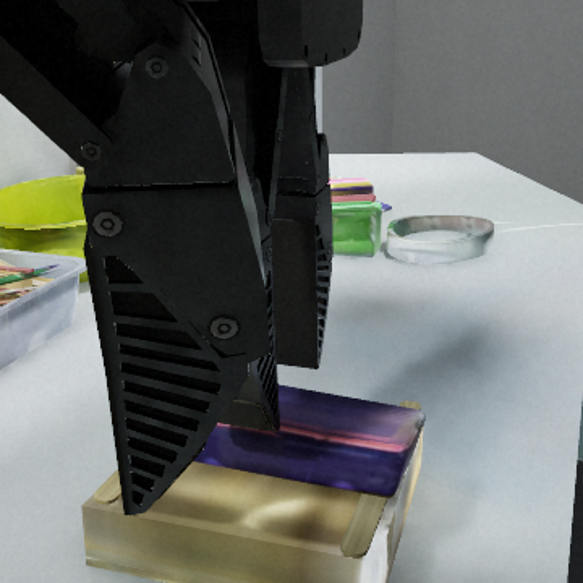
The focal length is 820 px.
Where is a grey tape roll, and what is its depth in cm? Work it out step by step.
Location: (459, 253)
Opposite edges: (387, 239), (493, 239)
Size in the image = 493 − 387 = 106 px
Actual size ≈ 8.3 cm
Distance from the camera = focal length × actual size ÷ size in the image = 820 × 8.3 ÷ 106 = 64.2 cm
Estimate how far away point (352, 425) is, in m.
0.319
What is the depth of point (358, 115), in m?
2.114
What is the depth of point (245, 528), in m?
0.297
